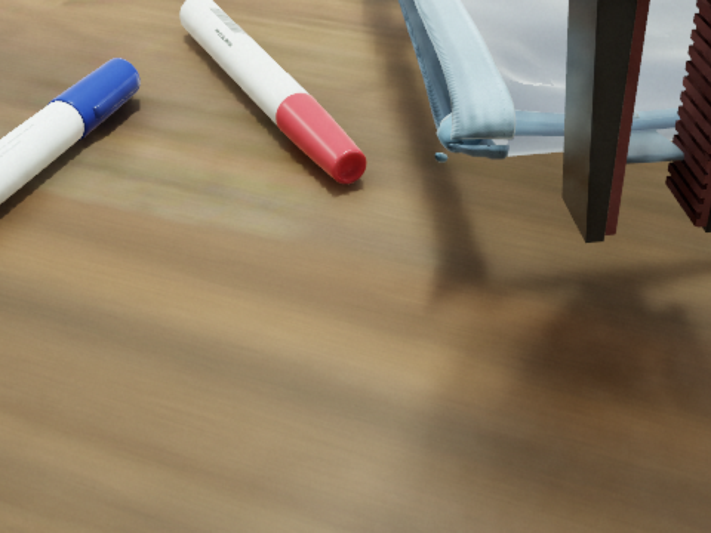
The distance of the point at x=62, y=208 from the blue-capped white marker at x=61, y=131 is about 1.3 inches.
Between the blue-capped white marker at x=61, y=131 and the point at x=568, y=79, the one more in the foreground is the point at x=568, y=79.
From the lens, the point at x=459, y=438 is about 10.0 inches away.
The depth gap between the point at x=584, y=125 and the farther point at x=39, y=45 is 7.7 inches.
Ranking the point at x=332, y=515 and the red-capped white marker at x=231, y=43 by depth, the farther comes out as the red-capped white marker at x=231, y=43.
